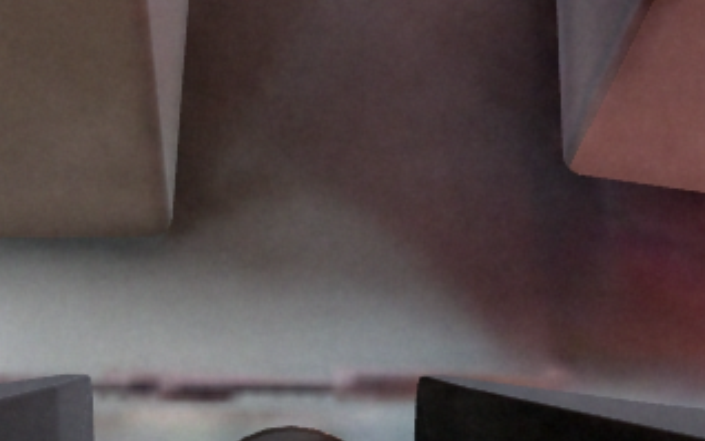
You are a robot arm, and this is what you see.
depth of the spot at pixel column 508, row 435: 61 mm
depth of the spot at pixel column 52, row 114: 87 mm
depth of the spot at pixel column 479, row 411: 67 mm
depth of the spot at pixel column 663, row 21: 93 mm
